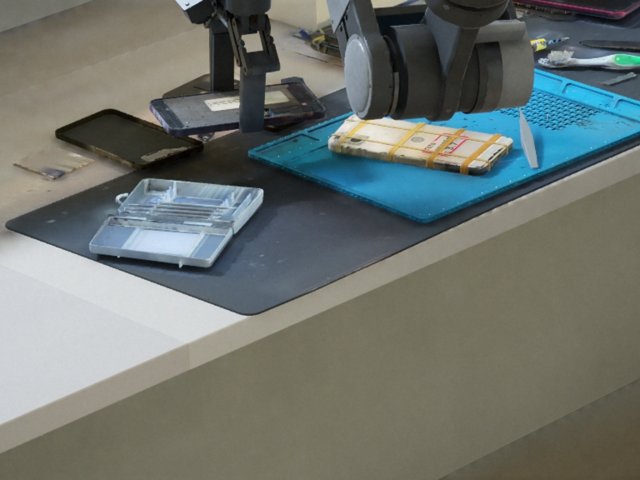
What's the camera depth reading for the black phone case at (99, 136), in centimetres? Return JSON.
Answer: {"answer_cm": 318}
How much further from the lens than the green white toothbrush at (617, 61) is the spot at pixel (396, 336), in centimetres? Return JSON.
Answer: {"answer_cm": 74}
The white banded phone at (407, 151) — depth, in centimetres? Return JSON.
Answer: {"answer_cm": 308}
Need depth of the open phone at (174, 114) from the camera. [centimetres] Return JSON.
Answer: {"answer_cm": 304}
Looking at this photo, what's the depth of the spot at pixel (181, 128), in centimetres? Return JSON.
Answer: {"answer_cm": 302}
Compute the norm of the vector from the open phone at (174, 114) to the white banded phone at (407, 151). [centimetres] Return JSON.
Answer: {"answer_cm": 22}
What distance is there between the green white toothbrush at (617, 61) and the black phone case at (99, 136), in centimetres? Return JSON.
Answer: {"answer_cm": 51}
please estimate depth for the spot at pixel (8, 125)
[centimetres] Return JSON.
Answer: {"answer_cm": 322}
